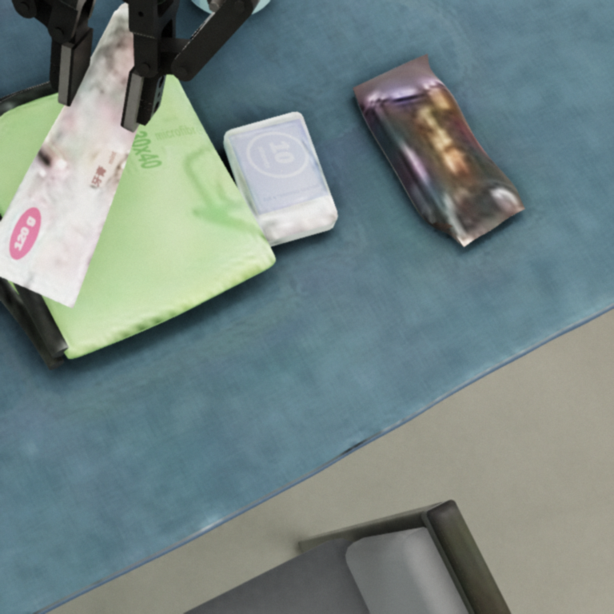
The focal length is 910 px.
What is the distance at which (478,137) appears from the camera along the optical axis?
59.0 centimetres

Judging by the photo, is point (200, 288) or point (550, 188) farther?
point (550, 188)

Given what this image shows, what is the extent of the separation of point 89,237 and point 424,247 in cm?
21.1

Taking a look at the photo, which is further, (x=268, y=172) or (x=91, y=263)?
(x=268, y=172)

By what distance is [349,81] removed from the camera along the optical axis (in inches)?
23.21

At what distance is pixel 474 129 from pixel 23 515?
0.36 m

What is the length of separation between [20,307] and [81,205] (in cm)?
8.5

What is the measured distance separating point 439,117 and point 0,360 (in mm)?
302

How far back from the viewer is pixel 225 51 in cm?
58.4

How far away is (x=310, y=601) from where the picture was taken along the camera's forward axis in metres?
0.82

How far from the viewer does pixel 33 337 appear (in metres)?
0.50

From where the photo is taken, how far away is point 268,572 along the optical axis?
84.5 centimetres

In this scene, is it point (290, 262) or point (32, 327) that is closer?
point (32, 327)

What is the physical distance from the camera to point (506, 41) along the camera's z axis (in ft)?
2.01

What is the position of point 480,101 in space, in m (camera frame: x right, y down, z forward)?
(0.114, -0.136, 0.598)

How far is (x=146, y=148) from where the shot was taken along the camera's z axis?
20.86 inches

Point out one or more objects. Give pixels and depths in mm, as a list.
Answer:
- dark wrapped snack [462, 195]: 557 mm

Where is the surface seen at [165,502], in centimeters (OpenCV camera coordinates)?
(-7.8, 10.8, 50.2)
